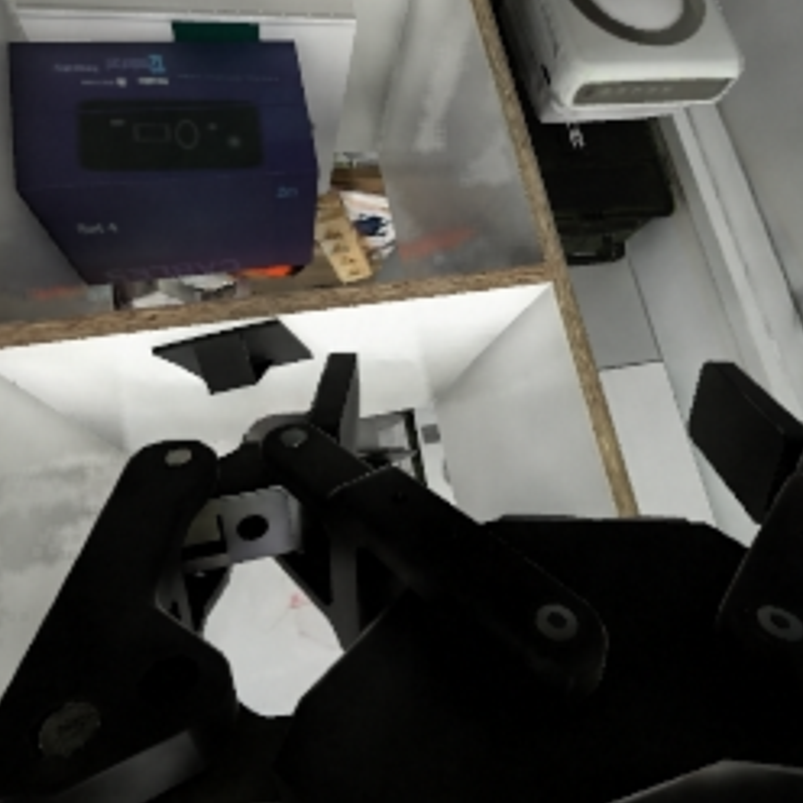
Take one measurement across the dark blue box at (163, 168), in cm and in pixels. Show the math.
Real span ≈ 16.9 cm
Edge pixels: (162, 42), (165, 278)
Span in the image = √((165 - 162)² + (278 - 42)²) = 236 px
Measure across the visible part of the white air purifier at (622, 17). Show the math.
Real span ≈ 48.1 cm
Edge pixels: (502, 17), (724, 17)
Span in the image = 724 - 502 = 222 px
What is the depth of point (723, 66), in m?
1.24
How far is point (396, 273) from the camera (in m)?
1.58
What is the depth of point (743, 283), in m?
1.43
